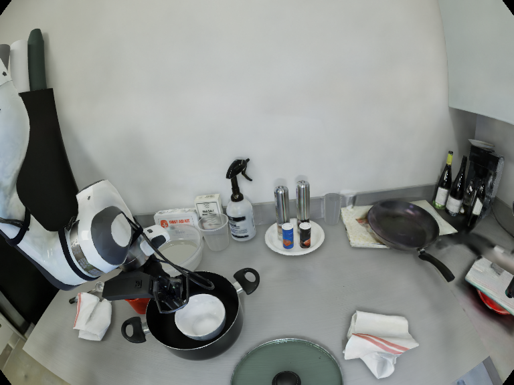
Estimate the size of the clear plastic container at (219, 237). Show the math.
True size ≈ 14.4 cm
Edges: (212, 213), (213, 250)
Size in the image = √((213 − 212)² + (250 − 213)²) = 37 px
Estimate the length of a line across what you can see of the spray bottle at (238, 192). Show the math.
True size ≈ 31.5 cm
Edges: (236, 159), (242, 241)
Size in the image = √((242 − 236)² + (241 − 159)²) = 82 px
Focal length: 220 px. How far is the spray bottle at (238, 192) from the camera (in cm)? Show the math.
Distance from the camera = focal length × true size / size in the image = 220 × 31.5 / 82 = 84.5 cm
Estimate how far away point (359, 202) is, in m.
0.871
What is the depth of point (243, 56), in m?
0.645
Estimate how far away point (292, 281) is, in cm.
62.0
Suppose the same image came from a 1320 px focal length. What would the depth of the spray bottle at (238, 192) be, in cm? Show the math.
Distance from the camera = focal length × true size / size in the image = 1320 × 31.5 / 82 = 507.1 cm
